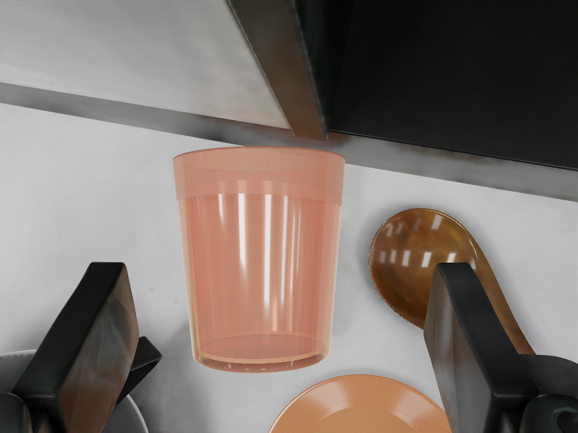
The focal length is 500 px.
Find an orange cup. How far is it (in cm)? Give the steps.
Pixel: (276, 269)
Edges: (258, 146), (258, 373)
Span in pixels = 373 - 146 = 227 px
Real span: about 8.4 cm
Distance = focal length * real span / span in pixels = 500 * 8.4 / 227 = 18.5 cm
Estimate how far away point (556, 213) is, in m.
0.231
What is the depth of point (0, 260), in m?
0.271
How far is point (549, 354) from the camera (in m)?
0.225
